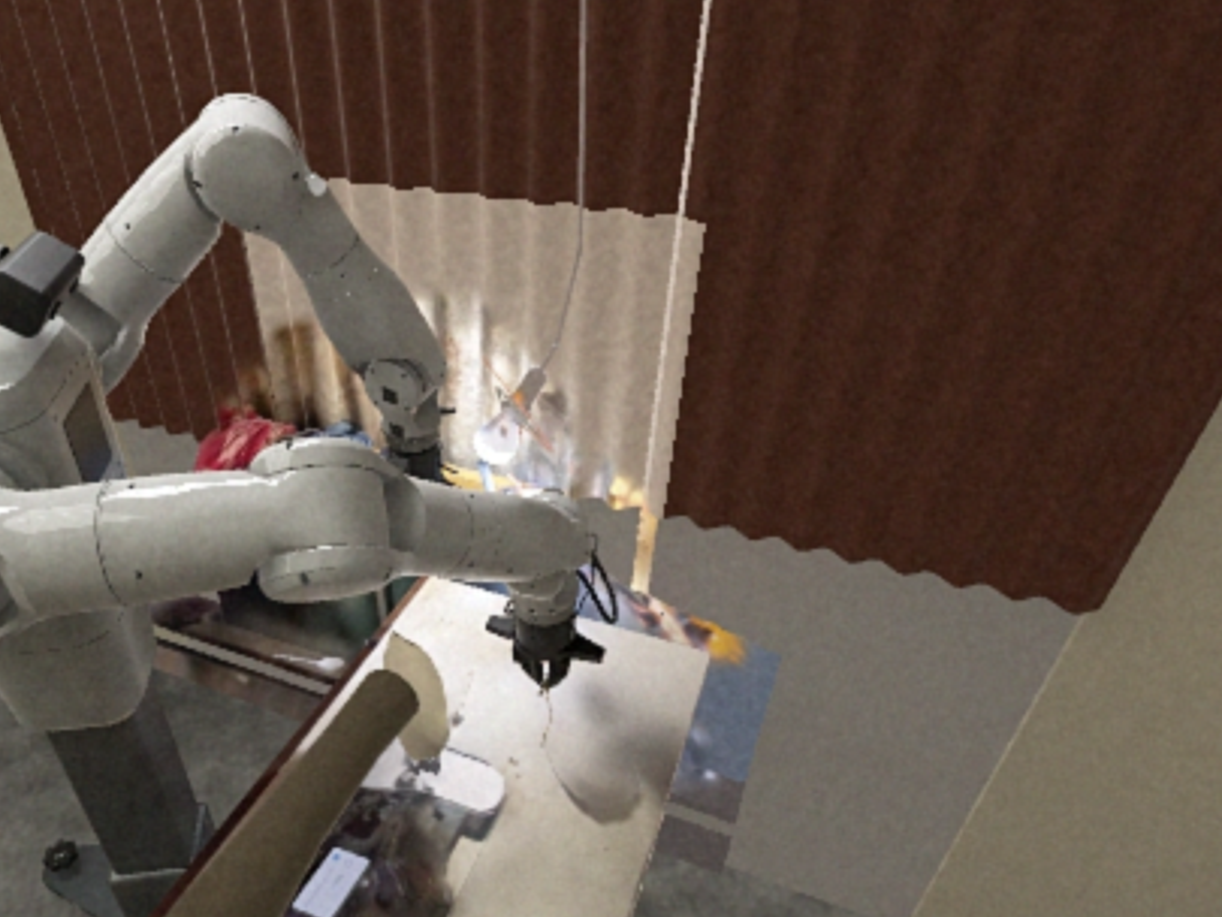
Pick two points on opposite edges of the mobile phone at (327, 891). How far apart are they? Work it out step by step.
Physical size ≈ 8.3 cm
Edge pixels: (309, 916), (354, 854)
Apparent size = √((354 − 309)² + (916 − 854)²) = 77 px
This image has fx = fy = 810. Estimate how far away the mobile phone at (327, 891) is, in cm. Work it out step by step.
Depth = focal length × physical size / apparent size = 810 × 8.3 / 77 = 87.3 cm
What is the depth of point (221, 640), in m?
1.78
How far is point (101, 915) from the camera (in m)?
1.63
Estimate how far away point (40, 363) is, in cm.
69.6
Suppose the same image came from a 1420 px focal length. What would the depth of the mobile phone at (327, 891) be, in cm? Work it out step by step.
Depth = focal length × physical size / apparent size = 1420 × 8.3 / 77 = 153.1 cm
